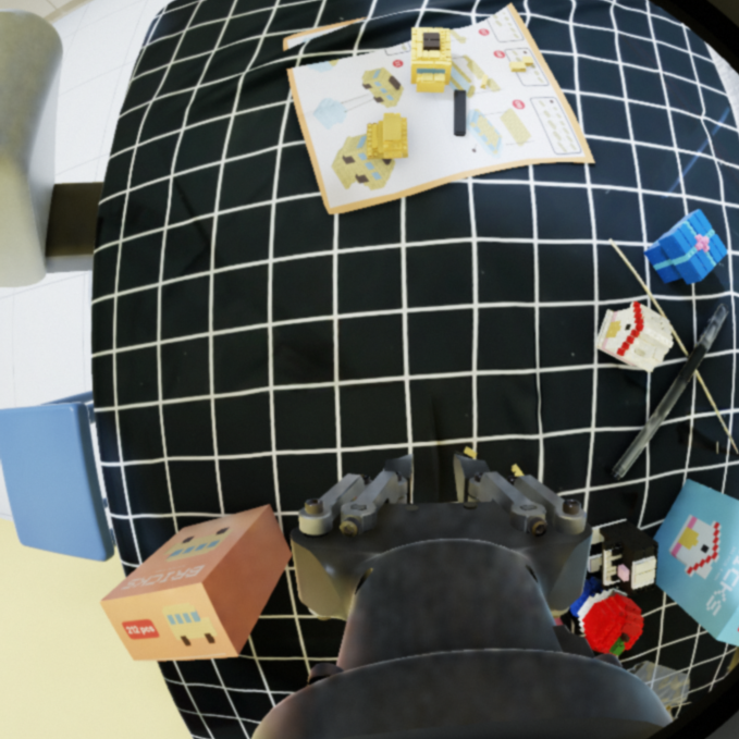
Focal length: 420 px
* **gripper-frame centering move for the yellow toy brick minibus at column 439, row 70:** 0.6 centimetres to the right / 25.3 centimetres up
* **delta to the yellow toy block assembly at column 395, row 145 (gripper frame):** 2.3 centimetres to the left / 19.3 centimetres up / 2.7 centimetres forward
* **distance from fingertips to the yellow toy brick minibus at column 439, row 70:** 25.4 centimetres
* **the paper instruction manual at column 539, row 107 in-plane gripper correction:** 7.9 centimetres to the right / 24.0 centimetres up
